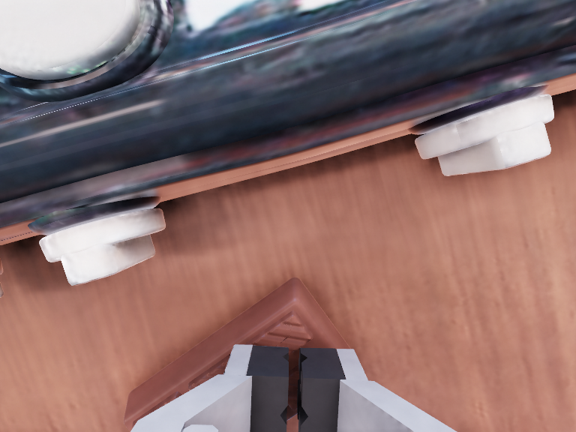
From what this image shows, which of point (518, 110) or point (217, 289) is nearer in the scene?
point (518, 110)

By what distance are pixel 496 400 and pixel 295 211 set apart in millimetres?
86

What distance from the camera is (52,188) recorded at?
62 mm

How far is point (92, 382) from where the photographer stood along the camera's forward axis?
0.344 feet

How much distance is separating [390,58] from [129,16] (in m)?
0.042

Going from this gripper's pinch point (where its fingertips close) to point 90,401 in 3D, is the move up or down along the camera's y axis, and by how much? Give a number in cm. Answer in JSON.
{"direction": "down", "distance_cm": 1.8}

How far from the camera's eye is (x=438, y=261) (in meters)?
0.098

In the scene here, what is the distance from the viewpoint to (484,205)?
0.315ft

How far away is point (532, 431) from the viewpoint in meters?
0.100

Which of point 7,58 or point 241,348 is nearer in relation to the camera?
point 7,58

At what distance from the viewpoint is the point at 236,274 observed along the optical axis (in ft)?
0.330

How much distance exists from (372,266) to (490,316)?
39mm

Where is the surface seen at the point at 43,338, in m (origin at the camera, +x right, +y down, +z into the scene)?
(-0.081, 0.040, 0.105)

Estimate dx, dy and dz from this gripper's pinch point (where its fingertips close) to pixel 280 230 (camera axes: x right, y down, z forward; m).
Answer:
(-0.003, -0.038, 0.010)

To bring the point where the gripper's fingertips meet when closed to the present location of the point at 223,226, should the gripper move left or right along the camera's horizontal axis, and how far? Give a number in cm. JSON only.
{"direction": "left", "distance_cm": 2.2}

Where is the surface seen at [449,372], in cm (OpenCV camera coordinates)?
(5.1, 4.9, 10.0)

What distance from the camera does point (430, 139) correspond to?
6.9 cm

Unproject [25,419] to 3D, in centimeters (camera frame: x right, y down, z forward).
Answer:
(-8.8, 6.8, 10.7)

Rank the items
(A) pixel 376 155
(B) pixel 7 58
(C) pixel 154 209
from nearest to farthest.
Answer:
1. (B) pixel 7 58
2. (C) pixel 154 209
3. (A) pixel 376 155

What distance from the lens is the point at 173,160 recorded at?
61 mm

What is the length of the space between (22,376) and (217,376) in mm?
84

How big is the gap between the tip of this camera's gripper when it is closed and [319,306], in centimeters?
1.9

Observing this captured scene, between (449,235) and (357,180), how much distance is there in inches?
1.29

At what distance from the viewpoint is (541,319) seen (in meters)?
0.098

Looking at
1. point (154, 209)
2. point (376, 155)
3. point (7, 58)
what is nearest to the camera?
point (7, 58)

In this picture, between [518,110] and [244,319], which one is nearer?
[518,110]

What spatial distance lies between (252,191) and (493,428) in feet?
0.350
